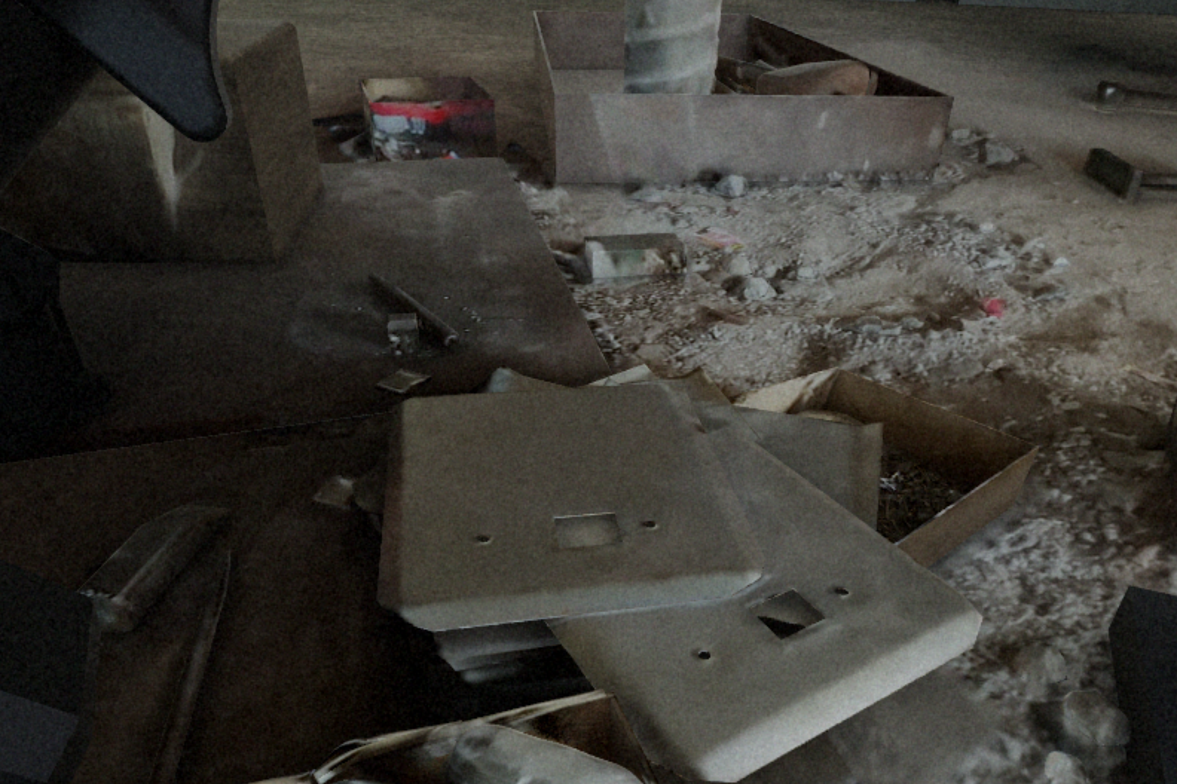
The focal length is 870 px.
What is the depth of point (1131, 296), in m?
0.790
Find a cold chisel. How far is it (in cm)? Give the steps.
Pixel: (167, 538)
Endpoints: (130, 536), (172, 578)
Size in pixels = √((172 − 130)² + (578 − 536)²) = 59 px
Real size ≈ 2.7 cm
Depth = focal length × real size ÷ size in pixels = 870 × 2.7 ÷ 59 = 39.8 cm
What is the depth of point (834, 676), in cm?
29.6
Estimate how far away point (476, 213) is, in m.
0.790
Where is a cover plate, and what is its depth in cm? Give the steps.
Pixel: (615, 455)
Endpoints: (383, 516), (735, 496)
Size in pixels = √((735 − 383)² + (516 − 496)²) = 353 px
Real size ≈ 14.6 cm
Depth = focal length × real size ÷ size in pixels = 870 × 14.6 ÷ 353 = 36.0 cm
